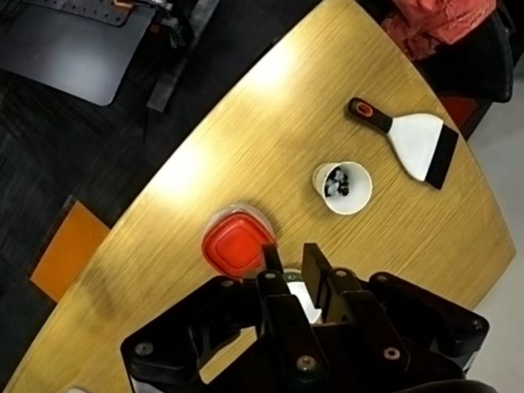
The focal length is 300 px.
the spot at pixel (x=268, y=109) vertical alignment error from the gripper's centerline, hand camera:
10.5 cm up.
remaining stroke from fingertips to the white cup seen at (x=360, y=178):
33.4 cm.
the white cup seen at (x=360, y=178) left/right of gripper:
Right.
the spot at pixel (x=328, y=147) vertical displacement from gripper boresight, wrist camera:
3.7 cm up.
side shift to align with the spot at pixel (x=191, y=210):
11.0 cm to the left.
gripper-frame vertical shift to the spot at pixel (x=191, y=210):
8.8 cm down.
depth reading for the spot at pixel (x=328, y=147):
54.8 cm.
